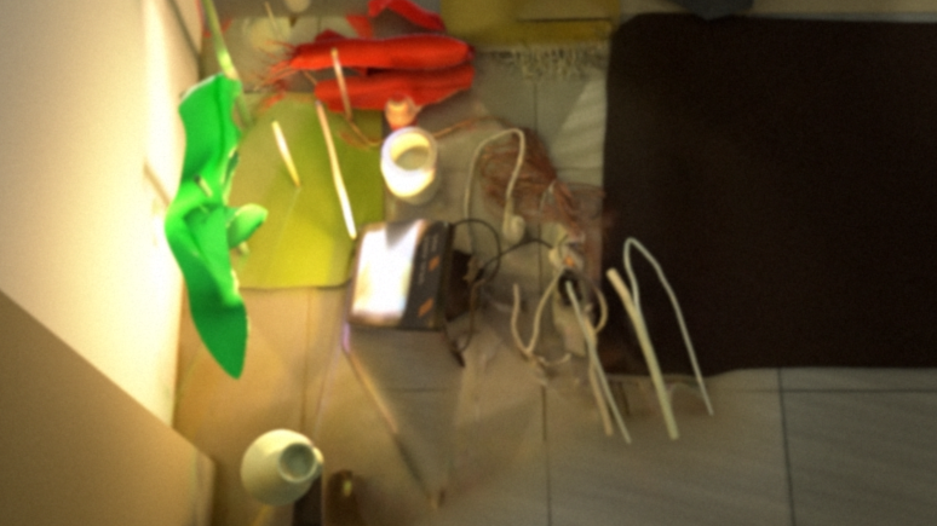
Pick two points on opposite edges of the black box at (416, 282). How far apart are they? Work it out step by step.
True size ≈ 19.2 cm
Edges: (413, 332), (420, 220)
Apparent size = √((420 - 413)² + (332 - 220)²) = 112 px
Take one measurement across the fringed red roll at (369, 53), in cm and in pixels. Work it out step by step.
True size ≈ 36.8 cm
Edges: (270, 65), (467, 43)
Apparent size = √((467 - 270)² + (65 - 43)²) = 198 px
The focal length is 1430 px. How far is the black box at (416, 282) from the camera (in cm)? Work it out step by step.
Depth = focal length × true size / apparent size = 1430 × 19.2 / 112 = 245.1 cm
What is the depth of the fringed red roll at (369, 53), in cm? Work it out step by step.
Depth = focal length × true size / apparent size = 1430 × 36.8 / 198 = 265.8 cm
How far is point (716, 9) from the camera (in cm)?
264.5
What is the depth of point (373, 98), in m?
2.61
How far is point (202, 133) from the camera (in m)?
2.23
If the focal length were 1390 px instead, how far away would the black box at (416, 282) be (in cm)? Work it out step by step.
Depth = focal length × true size / apparent size = 1390 × 19.2 / 112 = 238.3 cm
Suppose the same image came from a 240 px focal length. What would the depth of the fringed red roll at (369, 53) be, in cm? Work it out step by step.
Depth = focal length × true size / apparent size = 240 × 36.8 / 198 = 44.6 cm
